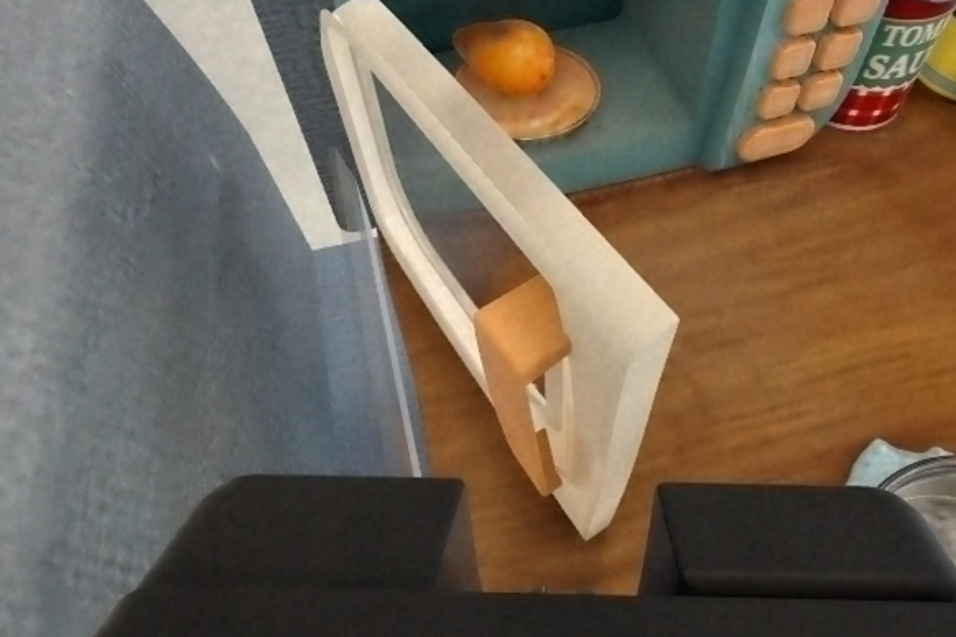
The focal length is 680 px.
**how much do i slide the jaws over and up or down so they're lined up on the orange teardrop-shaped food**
Left 1.9 centimetres; up 9.4 centimetres

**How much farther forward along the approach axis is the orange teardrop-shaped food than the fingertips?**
Around 20.5 centimetres

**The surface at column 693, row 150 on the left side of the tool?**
No

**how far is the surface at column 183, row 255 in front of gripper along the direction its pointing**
Around 18.8 centimetres

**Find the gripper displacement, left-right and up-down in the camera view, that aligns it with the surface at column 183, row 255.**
Left 18.5 centimetres; up 0.6 centimetres

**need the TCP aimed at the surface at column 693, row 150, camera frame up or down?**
Up

